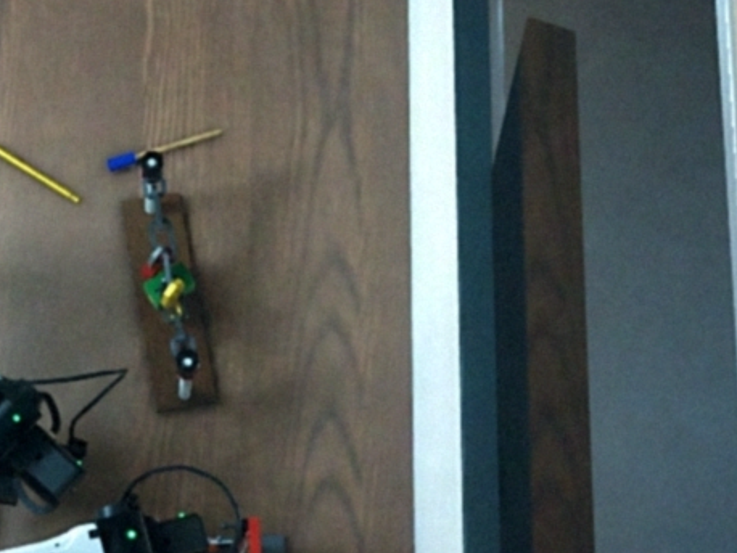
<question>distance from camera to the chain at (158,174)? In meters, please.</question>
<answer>2.21 metres</answer>
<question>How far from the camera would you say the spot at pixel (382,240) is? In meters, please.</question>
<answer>2.42 metres</answer>
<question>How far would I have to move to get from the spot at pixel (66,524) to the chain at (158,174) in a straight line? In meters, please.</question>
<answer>0.45 metres</answer>
